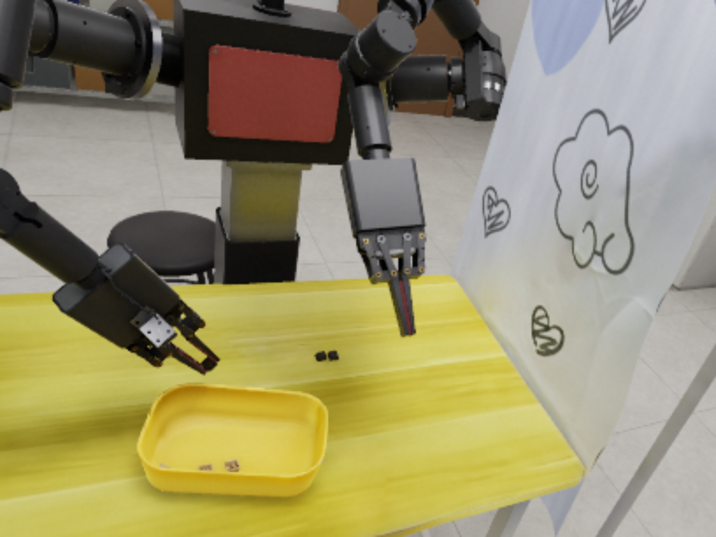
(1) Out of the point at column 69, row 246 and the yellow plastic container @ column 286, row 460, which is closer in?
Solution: The point at column 69, row 246 is closest.
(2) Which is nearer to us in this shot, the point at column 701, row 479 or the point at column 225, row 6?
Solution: The point at column 225, row 6, it seems.
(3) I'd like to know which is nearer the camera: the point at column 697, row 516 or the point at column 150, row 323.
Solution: The point at column 150, row 323 sits closer.
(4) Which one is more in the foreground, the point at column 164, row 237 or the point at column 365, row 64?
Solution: Should be the point at column 365, row 64.
